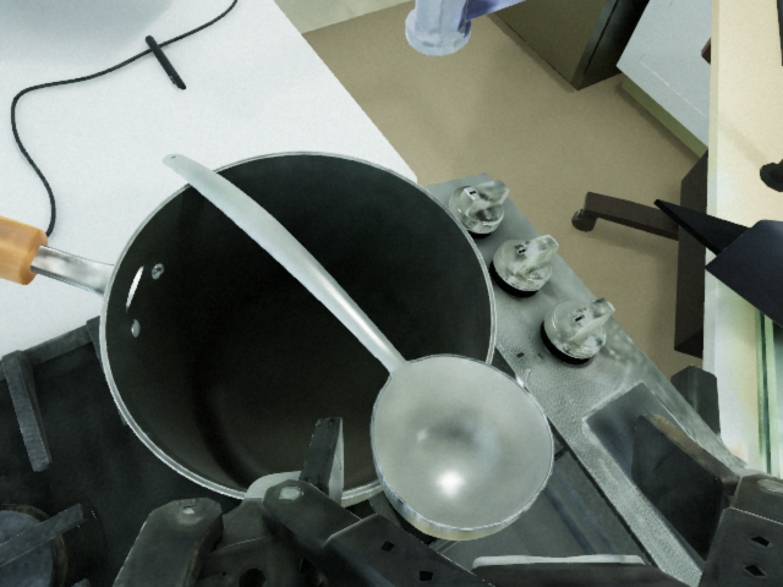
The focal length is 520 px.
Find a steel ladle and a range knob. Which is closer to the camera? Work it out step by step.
Steel ladle: pixel (455, 432), depth: about 22.6 cm
Range knob: pixel (474, 202), depth: about 45.7 cm
Comparison: 22.6 < 45.7
Answer: steel ladle
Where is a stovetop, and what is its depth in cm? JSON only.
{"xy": [18, 369], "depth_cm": 35.8}
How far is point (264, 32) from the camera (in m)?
0.600
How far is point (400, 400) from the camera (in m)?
0.213
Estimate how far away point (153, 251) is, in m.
0.278
